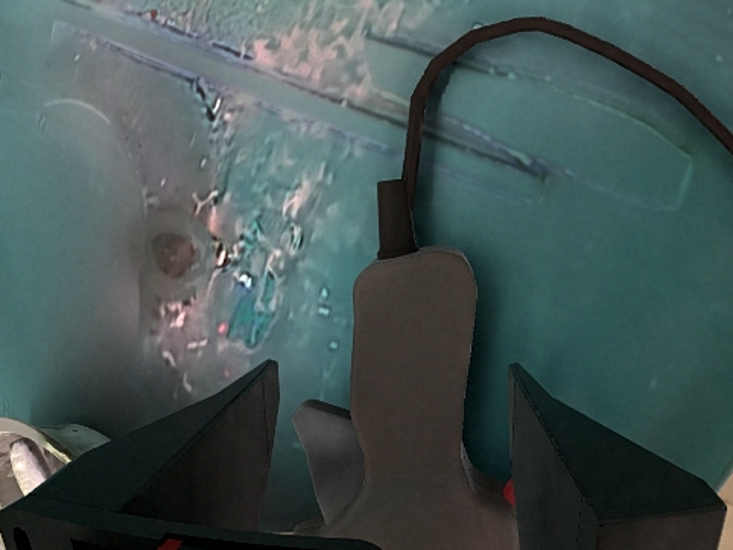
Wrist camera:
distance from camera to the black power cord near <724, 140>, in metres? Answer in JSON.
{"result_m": 0.14}

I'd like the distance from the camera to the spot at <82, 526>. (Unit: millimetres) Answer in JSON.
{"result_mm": 70}

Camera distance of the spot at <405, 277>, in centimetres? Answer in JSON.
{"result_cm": 16}

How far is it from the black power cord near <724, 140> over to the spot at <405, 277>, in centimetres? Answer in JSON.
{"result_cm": 10}

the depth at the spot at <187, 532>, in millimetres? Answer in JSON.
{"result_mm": 71}

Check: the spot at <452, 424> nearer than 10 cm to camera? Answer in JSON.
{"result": false}

